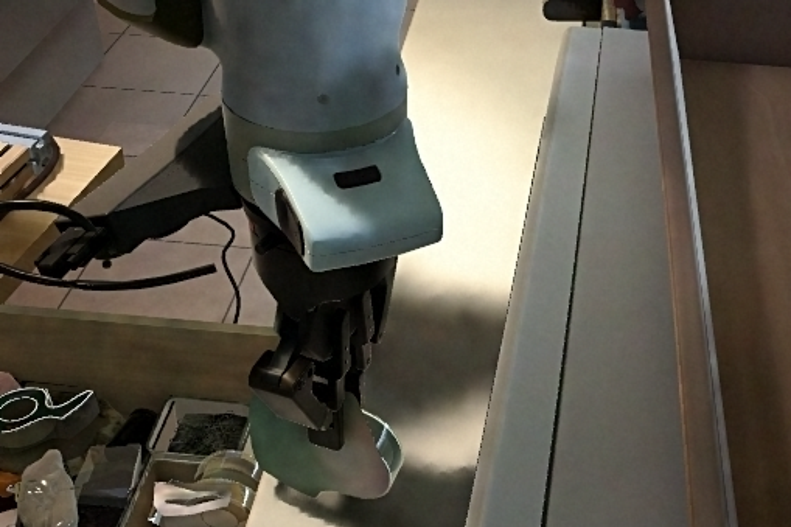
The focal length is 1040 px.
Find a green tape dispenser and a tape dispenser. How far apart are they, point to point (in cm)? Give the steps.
Green tape dispenser: at (355, 468), depth ≈ 63.7 cm
Tape dispenser: at (58, 420), depth ≈ 87.4 cm
Gap across the image ≈ 28.2 cm
Depth gap = 87.4 - 63.7 = 23.7 cm
Total distance = √(gap across the image² + depth gap²) = √(28.2² + 23.7²) = 36.8 cm
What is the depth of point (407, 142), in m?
0.486
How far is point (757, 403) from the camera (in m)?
0.312
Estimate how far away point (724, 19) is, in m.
0.487
